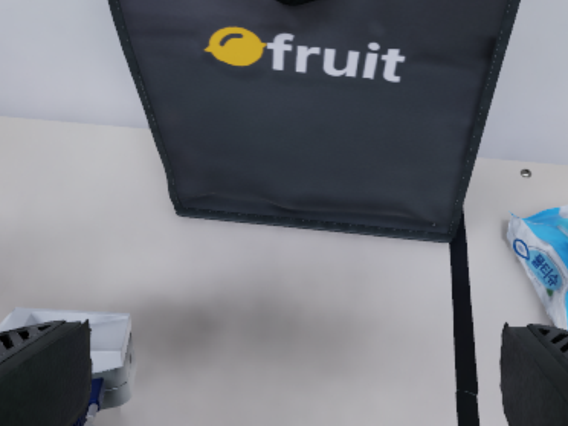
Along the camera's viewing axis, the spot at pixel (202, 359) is 18.7 inches out.
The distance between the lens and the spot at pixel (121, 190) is 24.1 inches.
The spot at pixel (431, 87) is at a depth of 16.0 inches.
